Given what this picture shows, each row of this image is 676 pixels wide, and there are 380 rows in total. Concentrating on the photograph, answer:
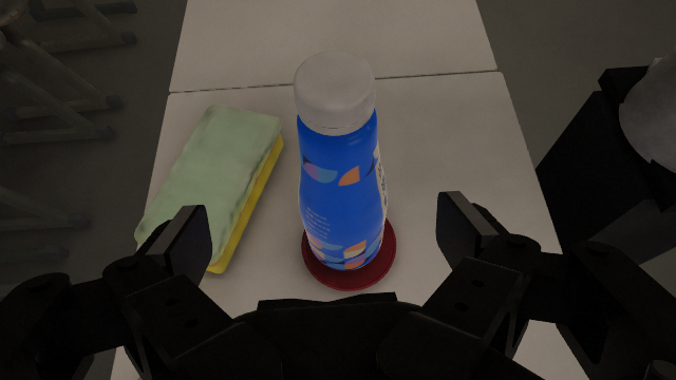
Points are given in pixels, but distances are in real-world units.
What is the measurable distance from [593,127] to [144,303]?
51.7cm

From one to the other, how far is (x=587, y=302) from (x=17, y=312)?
0.132 meters

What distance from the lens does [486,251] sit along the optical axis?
0.102 metres

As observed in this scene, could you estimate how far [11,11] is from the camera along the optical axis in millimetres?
1148

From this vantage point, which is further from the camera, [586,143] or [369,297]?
[586,143]

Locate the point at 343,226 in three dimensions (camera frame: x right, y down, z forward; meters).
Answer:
(0.004, 0.025, 0.271)

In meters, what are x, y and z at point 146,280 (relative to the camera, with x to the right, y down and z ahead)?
(-0.046, 0.022, 0.095)

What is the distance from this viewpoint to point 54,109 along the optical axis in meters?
1.295

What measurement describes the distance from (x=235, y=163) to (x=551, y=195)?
0.444 m

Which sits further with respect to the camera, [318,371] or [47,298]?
[47,298]

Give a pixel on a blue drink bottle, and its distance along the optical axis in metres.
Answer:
(352,200), 0.249 metres

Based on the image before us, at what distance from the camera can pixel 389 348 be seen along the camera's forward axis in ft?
0.203

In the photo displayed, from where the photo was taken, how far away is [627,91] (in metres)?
0.430

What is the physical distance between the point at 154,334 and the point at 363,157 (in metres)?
0.163

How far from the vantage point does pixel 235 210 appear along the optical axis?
0.352 metres

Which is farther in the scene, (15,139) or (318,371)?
(15,139)

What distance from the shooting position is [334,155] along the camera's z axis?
211 mm

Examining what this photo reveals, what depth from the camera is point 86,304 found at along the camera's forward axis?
9.6cm
